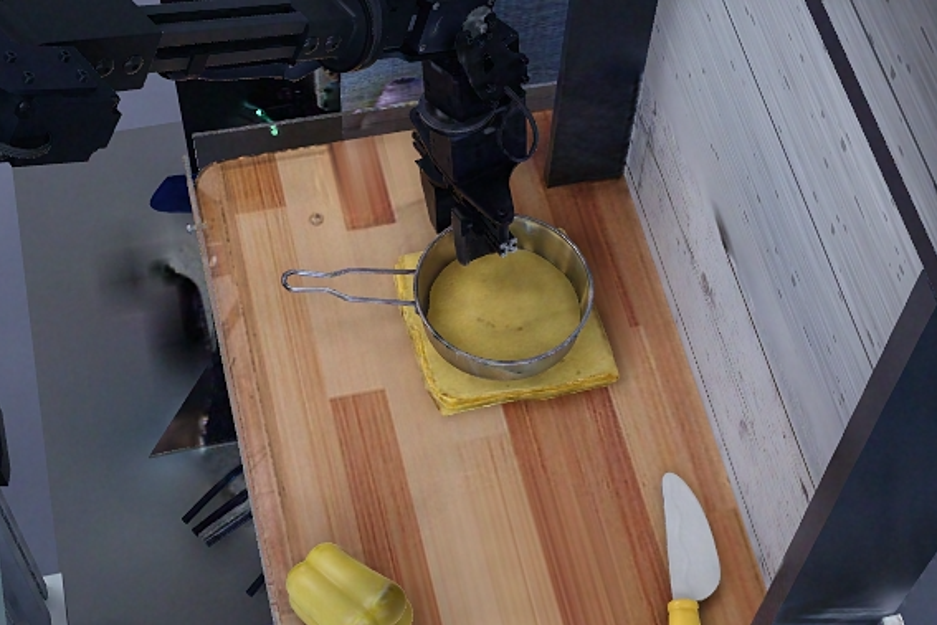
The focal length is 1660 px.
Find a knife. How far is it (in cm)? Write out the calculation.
Pixel: (683, 561)
Endpoints: (669, 567), (720, 566)
Size in the image = √((720 − 669)² + (567 − 566)²) = 51 px
Physical size ≈ 2.7 cm
Depth = focal length × physical size / size in the image = 1660 × 2.7 / 51 = 87.9 cm
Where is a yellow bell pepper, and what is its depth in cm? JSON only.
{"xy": [375, 605], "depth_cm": 81.2}
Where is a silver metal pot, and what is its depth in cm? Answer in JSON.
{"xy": [537, 242], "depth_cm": 95.9}
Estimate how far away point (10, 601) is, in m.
1.274
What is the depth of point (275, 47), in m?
0.727
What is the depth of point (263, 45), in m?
0.726
